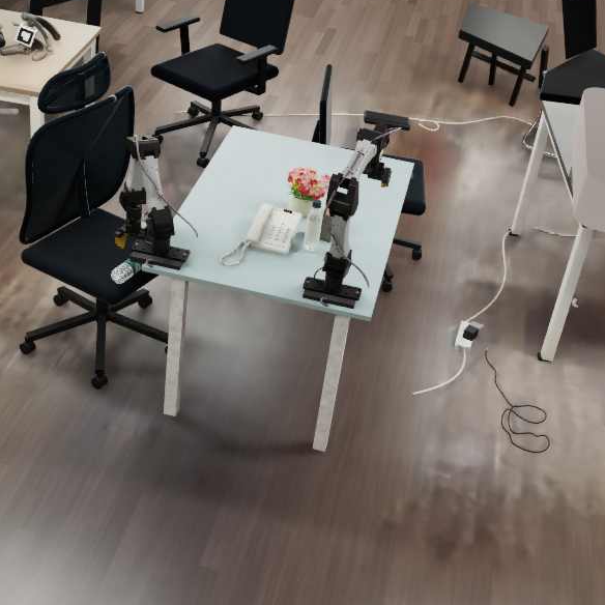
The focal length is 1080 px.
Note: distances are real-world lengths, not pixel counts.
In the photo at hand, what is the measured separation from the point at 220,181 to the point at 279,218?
0.422m

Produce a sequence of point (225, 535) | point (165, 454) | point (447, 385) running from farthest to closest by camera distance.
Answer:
point (447, 385), point (165, 454), point (225, 535)

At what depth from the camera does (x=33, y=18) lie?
204.64 inches

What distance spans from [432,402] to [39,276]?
1.856 meters

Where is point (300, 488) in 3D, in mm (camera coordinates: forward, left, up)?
(3981, 6, -687)

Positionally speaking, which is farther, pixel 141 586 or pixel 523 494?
pixel 523 494

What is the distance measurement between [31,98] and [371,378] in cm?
193.4

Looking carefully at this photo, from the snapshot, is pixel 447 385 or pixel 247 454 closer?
pixel 247 454

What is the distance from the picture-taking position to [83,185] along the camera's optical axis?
14.386 ft

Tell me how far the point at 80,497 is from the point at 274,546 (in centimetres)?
70.7

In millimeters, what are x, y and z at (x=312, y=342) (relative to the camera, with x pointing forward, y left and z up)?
(4727, -43, -175)

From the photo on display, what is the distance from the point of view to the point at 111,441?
4.062 metres

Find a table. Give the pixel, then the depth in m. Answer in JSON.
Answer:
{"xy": [563, 163], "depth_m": 4.816}

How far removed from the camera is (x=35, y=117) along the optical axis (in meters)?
4.808

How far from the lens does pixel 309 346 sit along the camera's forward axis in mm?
4700

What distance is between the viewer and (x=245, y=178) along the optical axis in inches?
170.90

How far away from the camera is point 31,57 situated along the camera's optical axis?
16.515 ft

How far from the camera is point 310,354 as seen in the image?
4.652 meters

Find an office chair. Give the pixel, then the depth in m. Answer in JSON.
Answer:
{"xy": [68, 180], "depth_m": 4.345}
